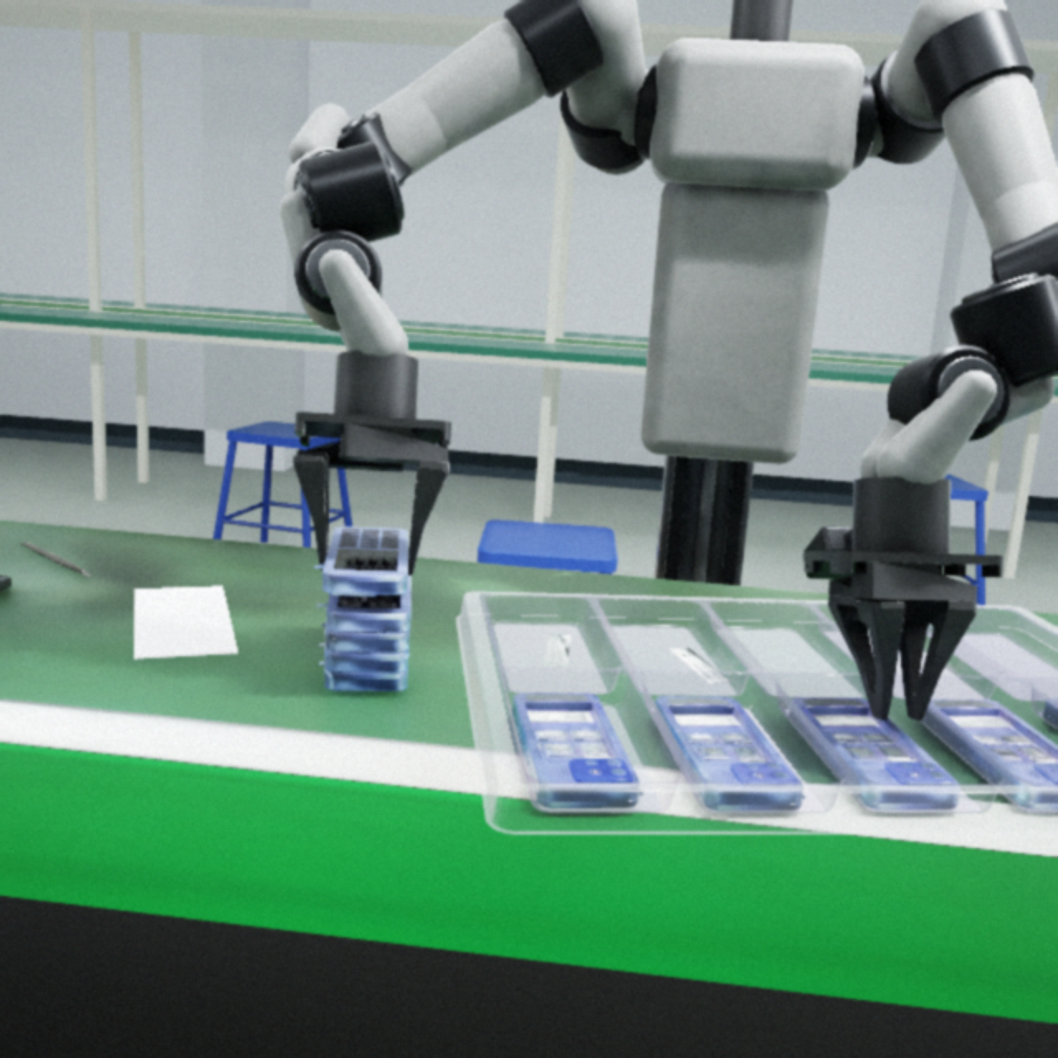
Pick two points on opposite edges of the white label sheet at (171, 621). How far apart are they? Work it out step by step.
Real size: about 7.0 cm
Opposite edges: (133, 623), (231, 620)
Apparent size = sqrt((231 - 133)^2 + (623 - 620)^2) = 98 px
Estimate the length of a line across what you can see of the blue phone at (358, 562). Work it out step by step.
Real size: about 5.5 cm
Opposite edges: (324, 562), (408, 562)
Apparent size = 408 - 324 = 84 px
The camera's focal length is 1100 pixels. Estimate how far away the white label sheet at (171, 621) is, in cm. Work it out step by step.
Distance from the camera = focal length * real size / apparent size = 1100 * 7.0 / 98 = 78.6 cm
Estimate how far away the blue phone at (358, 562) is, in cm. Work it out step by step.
Distance from the camera = focal length * real size / apparent size = 1100 * 5.5 / 84 = 72.0 cm
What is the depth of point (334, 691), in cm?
71.7
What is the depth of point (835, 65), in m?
1.039
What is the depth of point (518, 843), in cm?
54.4
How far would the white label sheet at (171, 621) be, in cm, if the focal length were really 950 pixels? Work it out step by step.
Distance from the camera = focal length * real size / apparent size = 950 * 7.0 / 98 = 67.9 cm
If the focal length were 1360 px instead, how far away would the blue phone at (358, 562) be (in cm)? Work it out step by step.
Distance from the camera = focal length * real size / apparent size = 1360 * 5.5 / 84 = 89.0 cm
